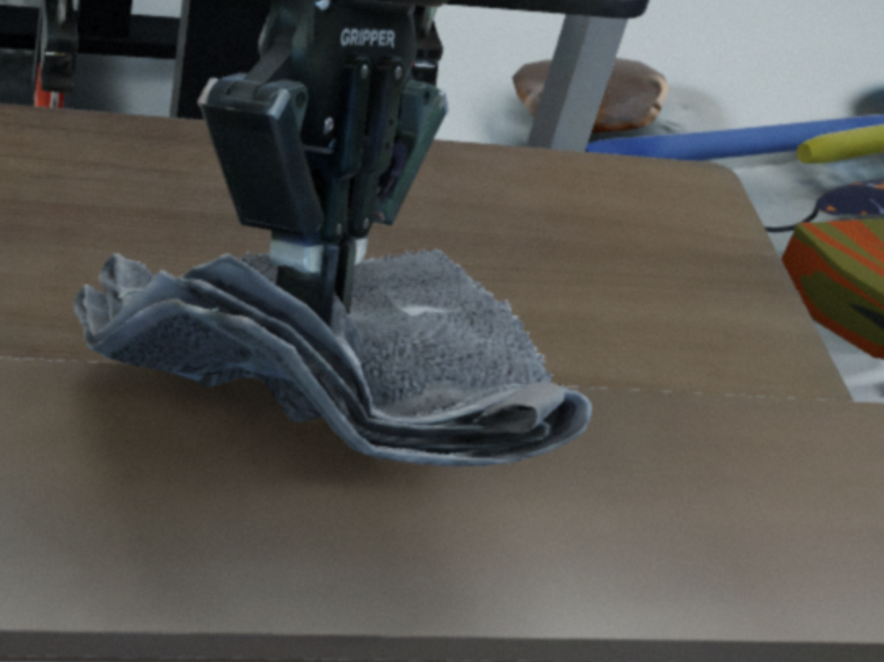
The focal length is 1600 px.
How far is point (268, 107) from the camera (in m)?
0.529
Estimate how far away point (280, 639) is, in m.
0.611
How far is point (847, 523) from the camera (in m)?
0.713
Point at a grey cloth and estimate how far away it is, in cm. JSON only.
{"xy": [438, 394], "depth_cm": 60.2}
